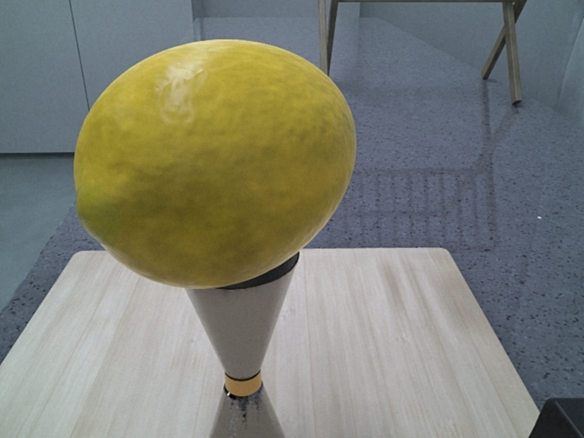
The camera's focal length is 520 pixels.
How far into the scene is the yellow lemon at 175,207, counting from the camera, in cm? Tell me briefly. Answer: Approximately 11.0 cm.
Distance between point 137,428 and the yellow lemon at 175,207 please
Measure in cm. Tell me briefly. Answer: Approximately 17.1 cm.
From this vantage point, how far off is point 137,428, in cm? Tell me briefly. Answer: Maybe 24.1 cm.
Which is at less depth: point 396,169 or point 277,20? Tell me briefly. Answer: Going with point 396,169.
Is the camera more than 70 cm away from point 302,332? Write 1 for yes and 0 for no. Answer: 0
